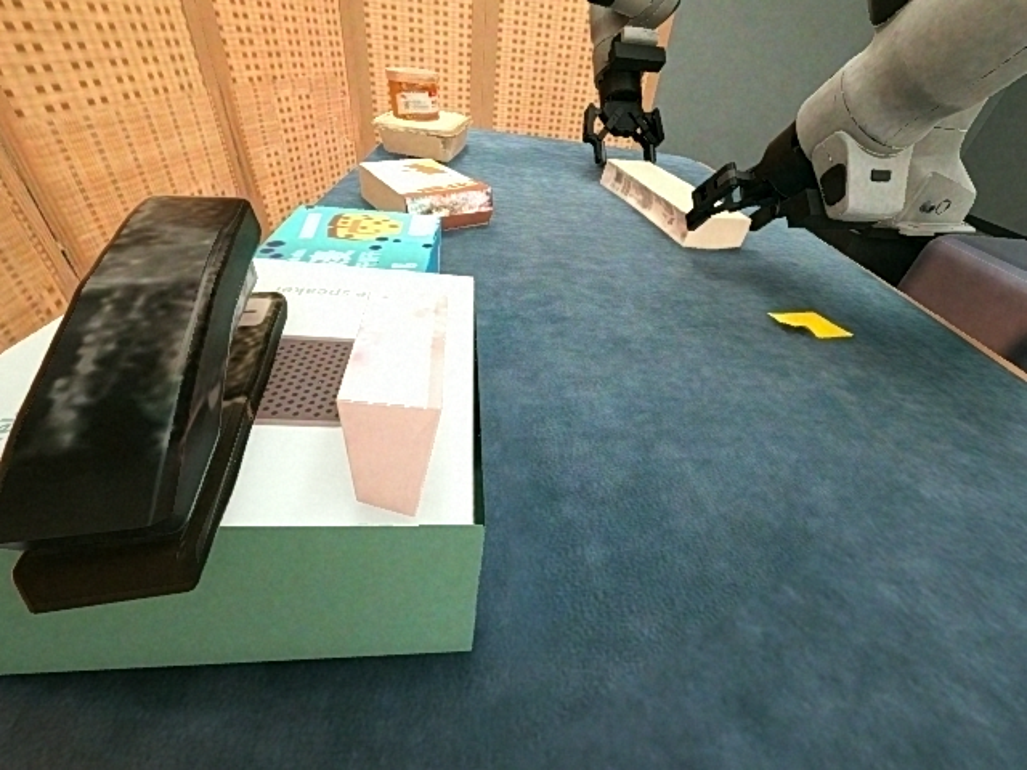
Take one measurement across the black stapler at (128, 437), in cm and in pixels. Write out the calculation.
Real span ≈ 12.4 cm
Opposite edges: (72, 609), (209, 196)
Span in the image = √((209 − 72)² + (609 − 196)²) = 435 px
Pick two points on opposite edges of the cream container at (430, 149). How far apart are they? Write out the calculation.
Real span ≈ 15.7 cm
Opposite edges: (383, 143), (465, 141)
Span in the image = √((465 − 383)² + (143 − 141)²) = 82 px
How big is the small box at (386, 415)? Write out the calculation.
Real span ≈ 6.6 cm
Opposite edges: (364, 503), (417, 293)
Span in the image = √((417 − 364)² + (503 − 293)²) = 217 px
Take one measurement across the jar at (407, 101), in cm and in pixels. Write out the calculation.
Real span ≈ 8.5 cm
Opposite edges: (390, 101), (438, 101)
Span in the image = 438 − 390 = 48 px
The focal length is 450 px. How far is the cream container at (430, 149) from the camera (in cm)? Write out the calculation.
Depth = focal length × real span ÷ span in the image = 450 × 15.7 ÷ 82 = 86.2 cm
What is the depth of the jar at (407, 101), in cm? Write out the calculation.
Depth = focal length × real span ÷ span in the image = 450 × 8.5 ÷ 48 = 79.7 cm
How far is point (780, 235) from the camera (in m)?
0.670
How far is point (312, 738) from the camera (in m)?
0.161
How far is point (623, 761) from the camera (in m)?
0.165
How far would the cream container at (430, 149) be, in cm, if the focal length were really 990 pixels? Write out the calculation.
Depth = focal length × real span ÷ span in the image = 990 × 15.7 ÷ 82 = 189.5 cm
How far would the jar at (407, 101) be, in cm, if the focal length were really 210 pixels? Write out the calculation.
Depth = focal length × real span ÷ span in the image = 210 × 8.5 ÷ 48 = 37.2 cm
